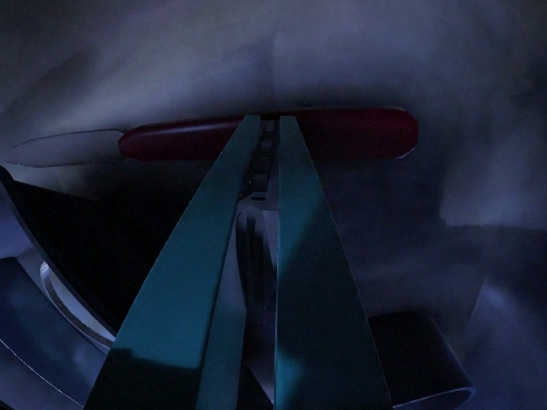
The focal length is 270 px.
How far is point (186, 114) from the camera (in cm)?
8.8
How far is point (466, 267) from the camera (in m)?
0.11
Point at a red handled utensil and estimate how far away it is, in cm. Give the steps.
Pixel: (77, 148)
Endpoints: (210, 116), (211, 160)
Span in the image = sqrt((211 - 210)^2 + (160 - 116)^2) = 44 px
Physical span ≈ 1.4 cm
Distance = focal length * physical span / span in the image = 270 * 1.4 / 44 = 8.6 cm
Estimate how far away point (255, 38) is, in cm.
7.7
